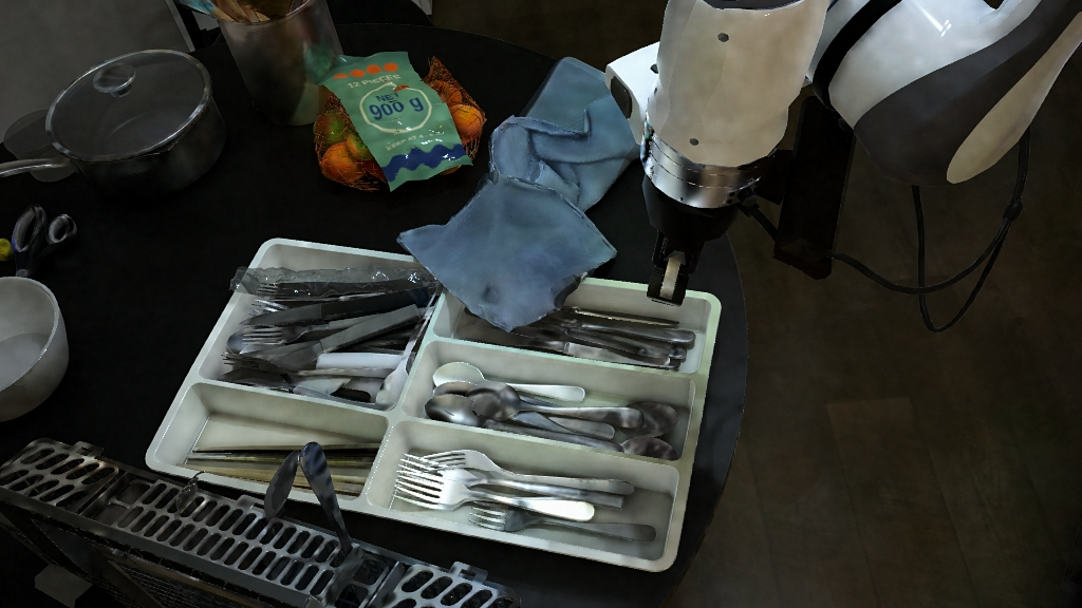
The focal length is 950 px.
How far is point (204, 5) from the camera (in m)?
1.098
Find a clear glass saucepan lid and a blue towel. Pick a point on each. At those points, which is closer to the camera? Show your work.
Clear glass saucepan lid: at (156, 91), depth ≈ 113.6 cm
Blue towel: at (538, 260), depth ≈ 97.3 cm
Comparison: 97.3 < 113.6
Closer to the camera: blue towel
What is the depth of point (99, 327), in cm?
105.8
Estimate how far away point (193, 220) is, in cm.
114.6
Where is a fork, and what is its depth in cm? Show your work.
Position in the image: (557, 509)
Edge pixels: (401, 483), (592, 516)
Apparent size = √((592 - 401)² + (516 - 483)²) = 194 px
Actual size ≈ 17.7 cm
Depth = focal length · actual size / apparent size = 950 · 17.7 / 194 = 86.7 cm
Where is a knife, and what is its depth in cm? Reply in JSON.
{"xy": [639, 331], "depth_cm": 95.6}
